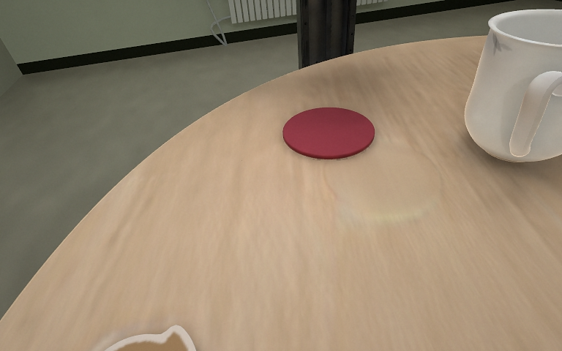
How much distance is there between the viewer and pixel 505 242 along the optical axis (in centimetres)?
21.0

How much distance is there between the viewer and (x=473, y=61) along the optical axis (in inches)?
17.39

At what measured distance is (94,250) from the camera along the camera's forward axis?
0.759 ft

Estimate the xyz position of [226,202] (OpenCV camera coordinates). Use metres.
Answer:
(-0.045, 0.022, 0.259)

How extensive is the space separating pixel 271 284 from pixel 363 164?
14.0cm

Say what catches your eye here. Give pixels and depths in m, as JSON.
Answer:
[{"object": "red coaster", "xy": [322, 128], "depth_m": 0.327}]

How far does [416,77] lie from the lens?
16.36 inches

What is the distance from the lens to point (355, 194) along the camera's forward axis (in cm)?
25.6

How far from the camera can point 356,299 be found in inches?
7.38

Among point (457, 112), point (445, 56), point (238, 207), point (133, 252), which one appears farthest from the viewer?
point (445, 56)

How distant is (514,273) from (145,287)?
0.755 feet

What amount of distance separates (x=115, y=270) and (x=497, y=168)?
307 mm

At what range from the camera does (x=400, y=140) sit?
30.9 cm

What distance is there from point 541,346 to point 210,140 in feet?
0.97

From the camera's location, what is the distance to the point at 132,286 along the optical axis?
0.675ft

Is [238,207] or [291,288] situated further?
[238,207]

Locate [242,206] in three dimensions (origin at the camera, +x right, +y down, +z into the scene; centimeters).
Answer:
(-3.1, 2.5, 25.5)
